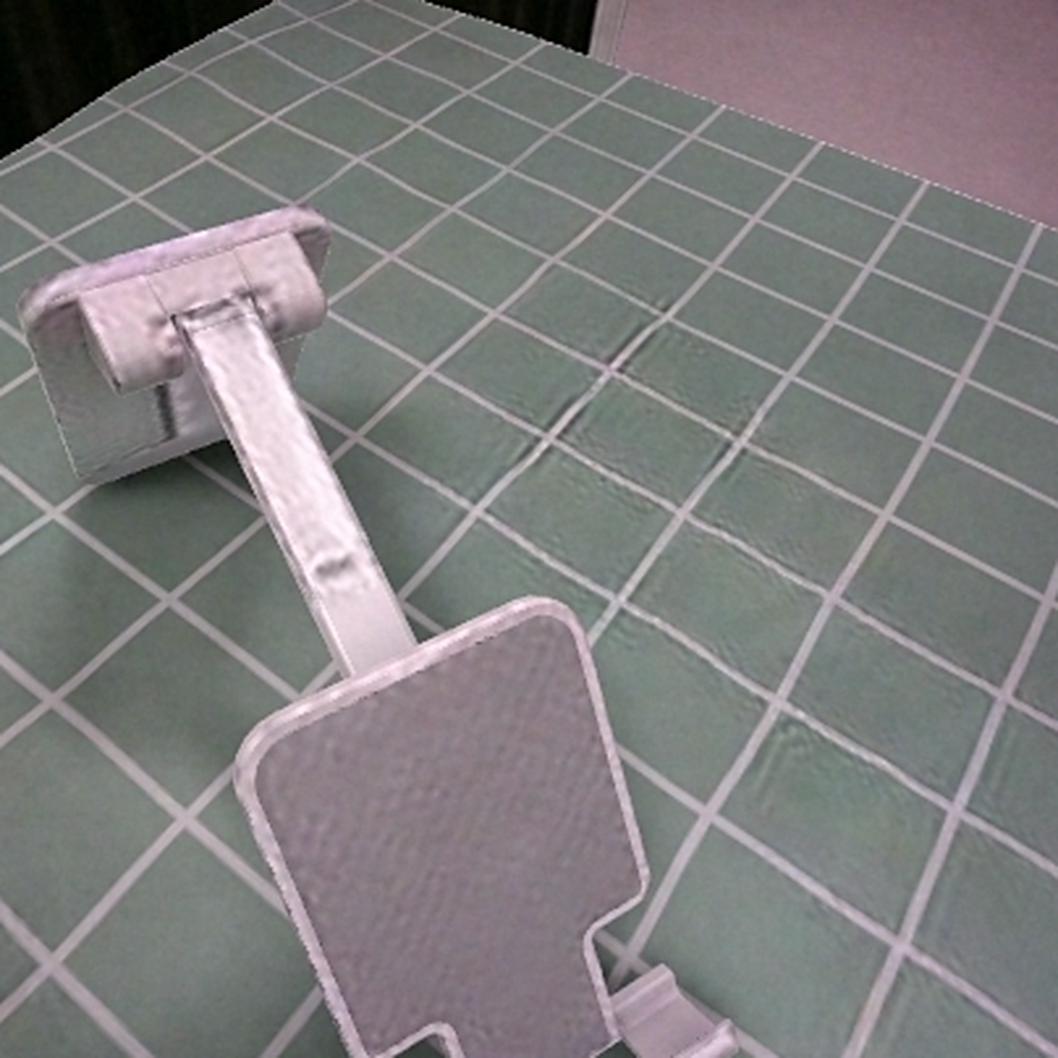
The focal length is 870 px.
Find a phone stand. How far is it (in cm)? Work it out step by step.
Position in the image: (501, 831)
Edges: (243, 741), (549, 597)
Apparent size = √((549 − 243)² + (741 − 597)²) = 338 px
Physical size ≈ 5.7 cm
Depth = focal length × physical size / apparent size = 870 × 5.7 / 338 = 14.7 cm
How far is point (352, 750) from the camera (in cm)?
14.2
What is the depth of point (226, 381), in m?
0.167
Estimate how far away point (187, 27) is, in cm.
60.8
